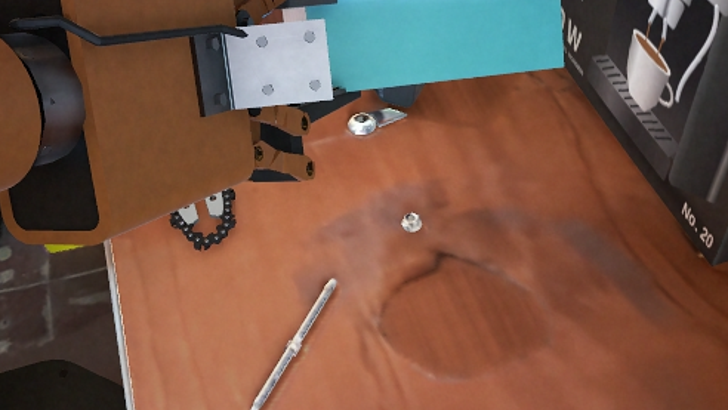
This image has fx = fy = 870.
Of the two, the black saw chain at x=188, y=228 and the teal box at x=500, y=6, the farther is the black saw chain.
As far as I can tell, the point at x=610, y=99 is 58.4 centimetres from the camera.
The black saw chain at x=188, y=228 lies at a distance from the teal box at x=500, y=6 of about 24.7 centimetres.
